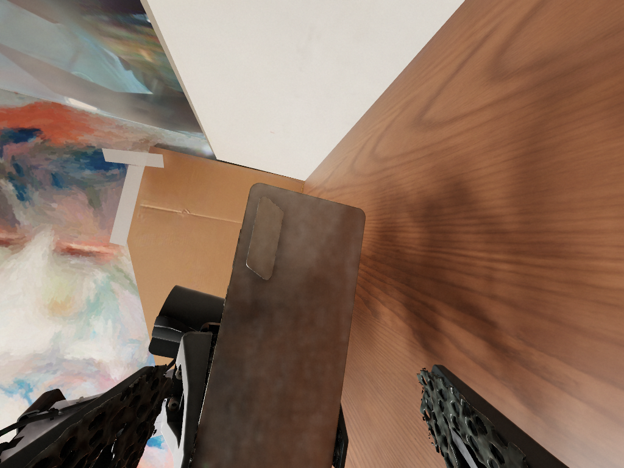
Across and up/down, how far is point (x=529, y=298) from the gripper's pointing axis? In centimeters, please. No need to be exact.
It's 14 centimeters right and 1 centimeter down in the gripper's frame.
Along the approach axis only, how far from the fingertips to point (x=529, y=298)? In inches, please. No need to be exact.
2 inches in the pointing direction.
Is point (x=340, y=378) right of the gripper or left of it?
Right.
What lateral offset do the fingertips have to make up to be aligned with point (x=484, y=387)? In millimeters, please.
My estimate is 123 millimeters right.
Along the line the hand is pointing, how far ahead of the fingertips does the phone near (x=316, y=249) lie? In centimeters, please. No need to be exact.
That'd be 6 centimeters.
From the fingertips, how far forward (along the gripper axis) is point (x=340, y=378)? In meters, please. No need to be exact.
I'd say 0.03 meters.
